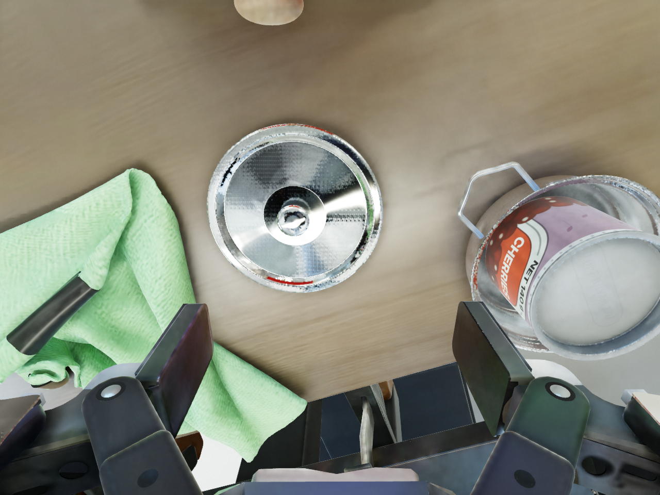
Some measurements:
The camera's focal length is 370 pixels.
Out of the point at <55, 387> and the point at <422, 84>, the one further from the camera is the point at <55, 387>.
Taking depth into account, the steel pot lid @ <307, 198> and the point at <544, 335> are 0.134 m apart.
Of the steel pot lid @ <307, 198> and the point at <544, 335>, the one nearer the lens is the point at <544, 335>.
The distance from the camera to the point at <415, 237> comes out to 0.213 m.
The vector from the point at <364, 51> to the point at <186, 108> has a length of 0.094 m.
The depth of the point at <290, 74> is 0.181 m.
